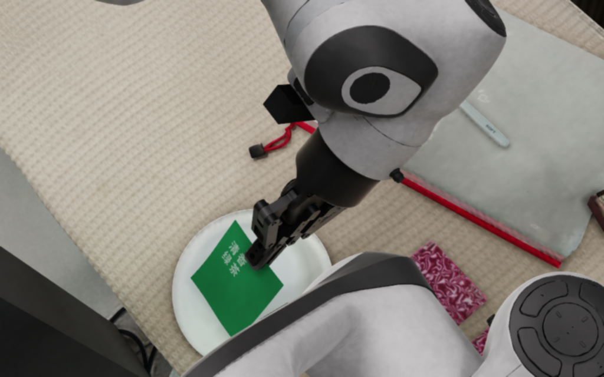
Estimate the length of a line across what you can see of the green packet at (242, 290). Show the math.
Physical size ≈ 8.4 cm
Edges: (212, 250), (260, 314)
Size in the image = √((260 − 212)² + (314 − 250)²) = 80 px
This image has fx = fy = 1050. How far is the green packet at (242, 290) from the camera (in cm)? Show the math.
Distance from the camera = focal length × physical size ÷ size in the image = 1050 × 8.4 ÷ 80 = 110.2 cm
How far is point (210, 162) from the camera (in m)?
1.162
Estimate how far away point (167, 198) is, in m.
1.154
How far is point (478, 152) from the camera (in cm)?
112.4
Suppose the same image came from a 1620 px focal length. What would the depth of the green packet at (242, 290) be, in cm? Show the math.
Distance from the camera = focal length × physical size ÷ size in the image = 1620 × 8.4 ÷ 80 = 170.1 cm
